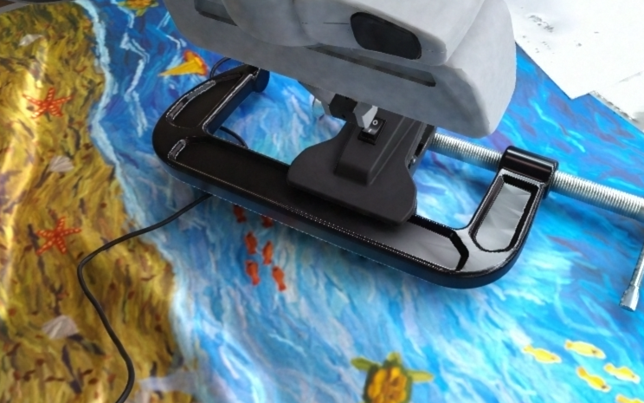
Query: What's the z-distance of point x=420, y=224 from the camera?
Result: 19.1 in
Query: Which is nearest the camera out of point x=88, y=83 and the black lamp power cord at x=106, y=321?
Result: the black lamp power cord at x=106, y=321
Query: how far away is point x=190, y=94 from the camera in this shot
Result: 23.1 in
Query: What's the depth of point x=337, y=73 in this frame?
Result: 15.0 in
